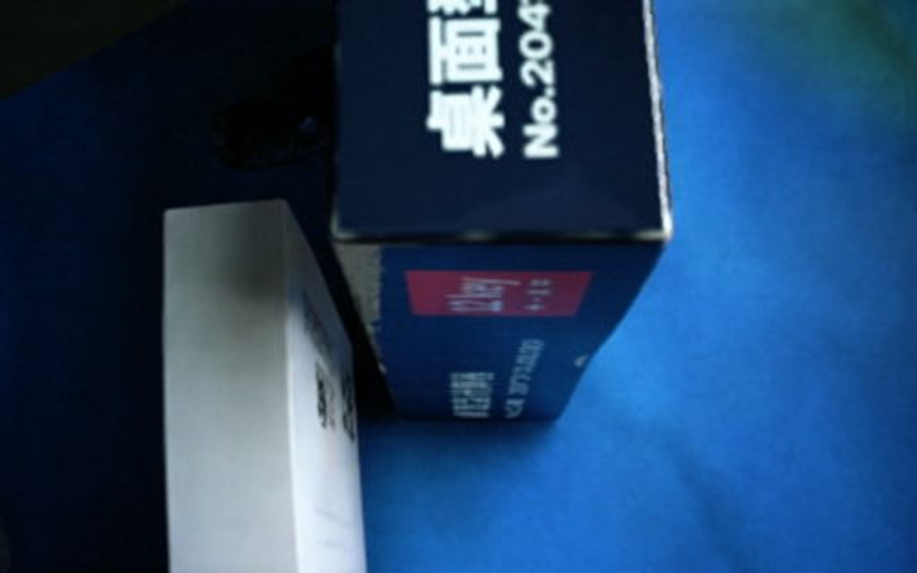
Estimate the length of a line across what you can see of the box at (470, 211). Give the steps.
Actual span ≈ 3.5 cm
Endpoints: (328, 211), (671, 211)
Apparent span = 671 - 328 = 343 px
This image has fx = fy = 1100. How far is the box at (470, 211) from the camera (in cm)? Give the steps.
Depth = focal length · actual span / apparent span = 1100 · 3.5 / 343 = 11.2 cm
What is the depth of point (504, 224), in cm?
11.3
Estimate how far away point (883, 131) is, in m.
0.26
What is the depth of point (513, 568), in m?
0.24
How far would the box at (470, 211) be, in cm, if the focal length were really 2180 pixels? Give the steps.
Depth = focal length · actual span / apparent span = 2180 · 3.5 / 343 = 22.2 cm
